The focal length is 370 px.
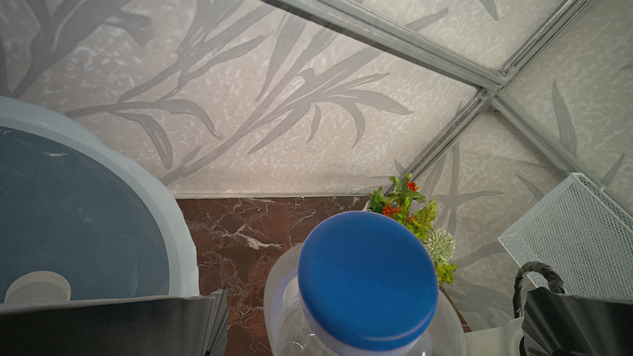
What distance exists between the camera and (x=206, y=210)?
2.091 feet

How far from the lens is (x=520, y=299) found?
0.36 m

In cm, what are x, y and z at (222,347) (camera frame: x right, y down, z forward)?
(-2.0, 3.7, 8.2)

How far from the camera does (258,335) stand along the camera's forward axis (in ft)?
1.75

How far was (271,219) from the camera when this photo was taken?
0.71m

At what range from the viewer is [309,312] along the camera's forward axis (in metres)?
0.07

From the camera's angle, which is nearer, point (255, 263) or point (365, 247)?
point (365, 247)

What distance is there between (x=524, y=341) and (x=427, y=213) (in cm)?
55.9

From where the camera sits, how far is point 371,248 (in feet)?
0.26

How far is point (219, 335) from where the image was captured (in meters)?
0.08

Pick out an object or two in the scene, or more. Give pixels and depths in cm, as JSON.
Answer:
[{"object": "white wire mesh basket", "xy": [565, 183], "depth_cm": 65.8}]

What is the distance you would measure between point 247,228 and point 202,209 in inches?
3.26

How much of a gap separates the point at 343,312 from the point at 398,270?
0.01 metres

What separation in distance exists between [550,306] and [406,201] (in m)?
0.58

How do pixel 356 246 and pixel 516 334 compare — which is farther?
pixel 516 334

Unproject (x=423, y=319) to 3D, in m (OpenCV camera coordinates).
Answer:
(0.020, 0.027, 0.071)

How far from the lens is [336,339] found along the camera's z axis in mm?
69

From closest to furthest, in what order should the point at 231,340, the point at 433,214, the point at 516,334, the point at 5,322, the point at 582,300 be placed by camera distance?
the point at 5,322 → the point at 582,300 → the point at 516,334 → the point at 231,340 → the point at 433,214
